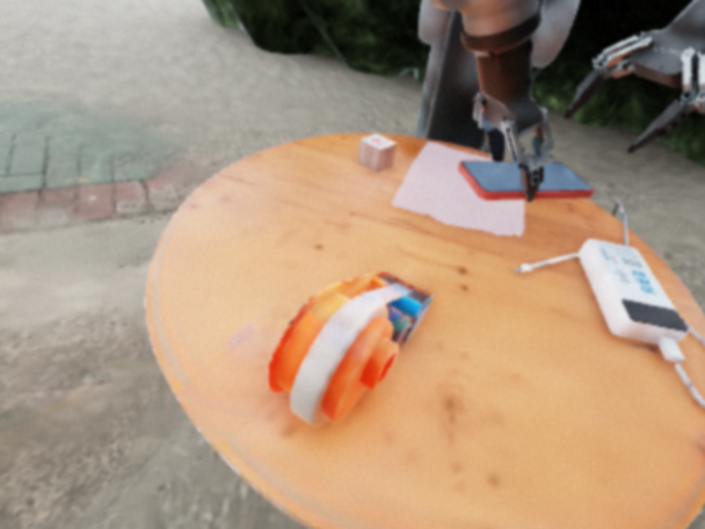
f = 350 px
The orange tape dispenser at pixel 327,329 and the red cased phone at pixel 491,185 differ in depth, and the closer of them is the orange tape dispenser.
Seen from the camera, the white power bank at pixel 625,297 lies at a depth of 14 inches.
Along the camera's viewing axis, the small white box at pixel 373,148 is 22 inches out.
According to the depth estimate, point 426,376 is 12 inches from the camera.
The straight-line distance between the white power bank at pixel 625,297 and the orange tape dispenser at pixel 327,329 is 14 inches.
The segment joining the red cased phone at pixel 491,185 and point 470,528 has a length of 13 inches.
